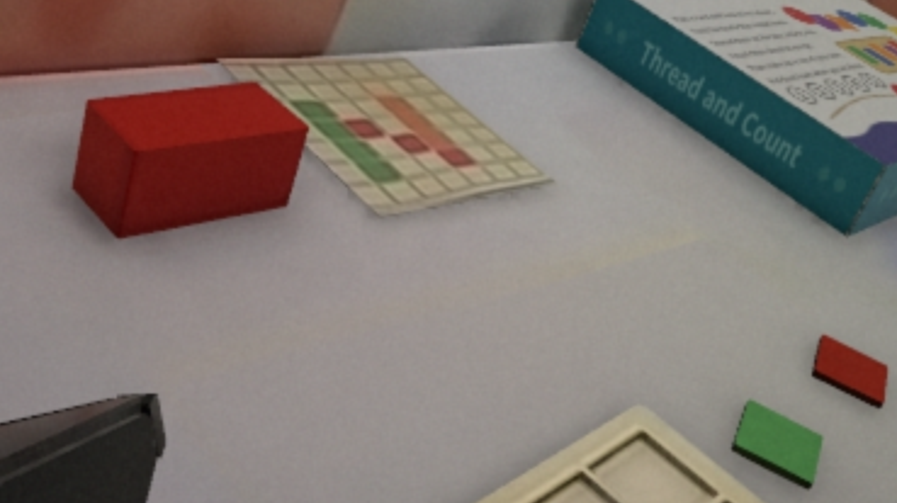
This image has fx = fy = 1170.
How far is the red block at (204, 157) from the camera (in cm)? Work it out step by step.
Physical size: about 6.3 cm
Opposite edges: (75, 171), (303, 147)
Size in pixels = sqrt((303 - 75)^2 + (171 - 147)^2) = 229 px
Depth = focal length * physical size / size in pixels = 1170 * 6.3 / 229 = 32.2 cm
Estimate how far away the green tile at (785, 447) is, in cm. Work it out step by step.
Physical size: about 2.5 cm
Opposite edges: (739, 424), (816, 463)
Size in pixels = sqrt((816 - 739)^2 + (463 - 424)^2) = 86 px
Depth = focal length * physical size / size in pixels = 1170 * 2.5 / 86 = 34.0 cm
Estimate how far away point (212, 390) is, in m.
0.283
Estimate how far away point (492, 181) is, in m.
0.414
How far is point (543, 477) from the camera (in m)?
0.289
